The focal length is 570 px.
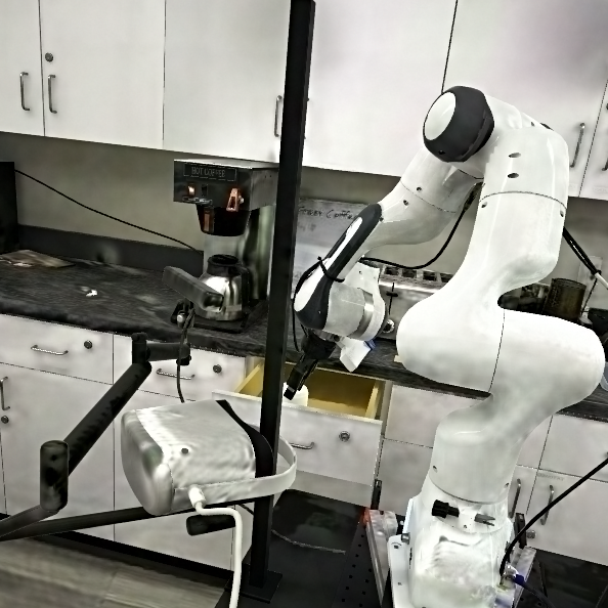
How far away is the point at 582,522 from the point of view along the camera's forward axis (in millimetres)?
1437

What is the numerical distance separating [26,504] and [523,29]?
2.04 meters

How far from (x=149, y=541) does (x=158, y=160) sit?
52.31 inches

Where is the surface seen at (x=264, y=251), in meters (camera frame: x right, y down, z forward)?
(-0.120, -0.159, 1.739)

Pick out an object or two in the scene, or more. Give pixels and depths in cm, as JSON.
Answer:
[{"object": "rounded silver-grey box", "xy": [228, 446], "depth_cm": 68.1}]

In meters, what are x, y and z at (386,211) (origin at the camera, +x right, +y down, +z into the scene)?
(0.138, -0.154, 0.960)

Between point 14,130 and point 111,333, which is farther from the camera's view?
point 14,130

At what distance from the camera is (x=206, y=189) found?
1503mm

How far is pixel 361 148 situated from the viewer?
162.4 cm

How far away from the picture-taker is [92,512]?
1.80 metres

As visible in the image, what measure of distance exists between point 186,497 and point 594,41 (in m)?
1.45

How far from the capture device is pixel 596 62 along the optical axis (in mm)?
1448

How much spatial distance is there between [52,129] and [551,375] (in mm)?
1705

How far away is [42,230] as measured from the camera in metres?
2.27

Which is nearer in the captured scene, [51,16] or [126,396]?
[126,396]

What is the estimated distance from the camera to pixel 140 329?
158.9cm

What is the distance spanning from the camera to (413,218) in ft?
3.11
